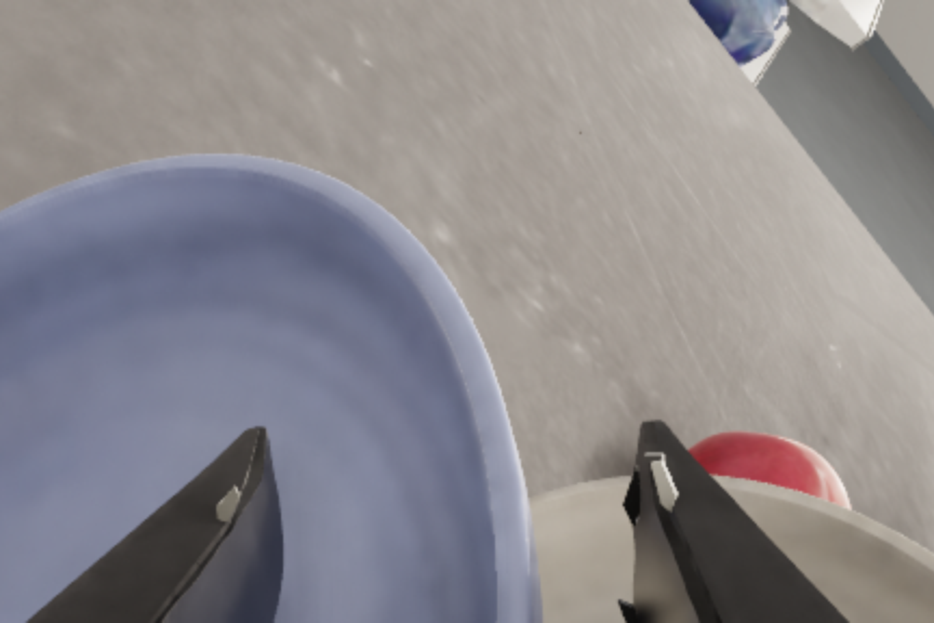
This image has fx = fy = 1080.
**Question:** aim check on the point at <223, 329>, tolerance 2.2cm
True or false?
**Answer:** False

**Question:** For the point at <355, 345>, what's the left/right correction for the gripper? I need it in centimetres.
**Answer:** About 1.5cm to the left, I think.

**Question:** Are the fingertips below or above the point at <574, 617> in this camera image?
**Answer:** The fingertips appear above the point at <574, 617> in the camera image.

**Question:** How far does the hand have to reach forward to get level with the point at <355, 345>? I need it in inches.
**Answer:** The point at <355, 345>: 1.5in.

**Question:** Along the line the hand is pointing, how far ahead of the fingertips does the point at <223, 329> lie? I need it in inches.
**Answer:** 2.3in more.

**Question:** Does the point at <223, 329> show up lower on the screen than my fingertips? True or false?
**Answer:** False.

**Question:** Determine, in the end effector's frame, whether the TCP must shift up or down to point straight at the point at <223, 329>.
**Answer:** Move down.

